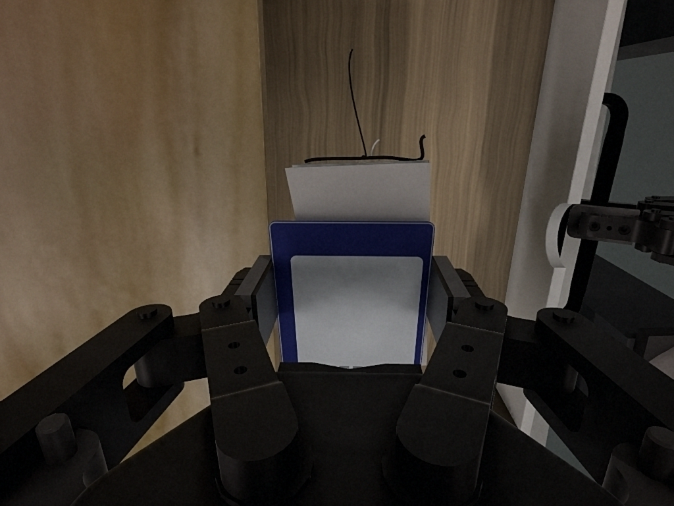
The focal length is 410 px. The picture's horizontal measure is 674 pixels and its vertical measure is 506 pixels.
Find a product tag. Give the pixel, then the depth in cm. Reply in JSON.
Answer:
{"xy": [323, 256], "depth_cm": 14.2}

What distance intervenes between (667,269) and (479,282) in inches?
52.78

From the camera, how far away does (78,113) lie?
0.669 feet

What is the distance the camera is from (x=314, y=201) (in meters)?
0.139

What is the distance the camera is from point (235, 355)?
81 millimetres

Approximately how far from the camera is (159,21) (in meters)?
0.189

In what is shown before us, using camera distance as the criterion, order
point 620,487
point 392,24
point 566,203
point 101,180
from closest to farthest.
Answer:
1. point 620,487
2. point 101,180
3. point 566,203
4. point 392,24

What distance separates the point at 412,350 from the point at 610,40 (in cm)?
19.0

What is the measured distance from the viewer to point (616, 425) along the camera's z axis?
3.14 inches

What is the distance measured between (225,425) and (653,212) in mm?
283

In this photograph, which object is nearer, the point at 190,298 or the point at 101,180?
the point at 101,180

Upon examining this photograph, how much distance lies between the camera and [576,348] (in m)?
0.090

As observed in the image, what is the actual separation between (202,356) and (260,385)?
4.5 centimetres

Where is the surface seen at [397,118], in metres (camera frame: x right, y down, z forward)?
(0.041, -0.092, 0.277)

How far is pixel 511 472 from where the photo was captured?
0.062m

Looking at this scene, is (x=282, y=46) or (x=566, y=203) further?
(x=282, y=46)

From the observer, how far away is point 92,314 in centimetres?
24.3

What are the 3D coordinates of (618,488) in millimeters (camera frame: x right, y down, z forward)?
(48, 40, 70)
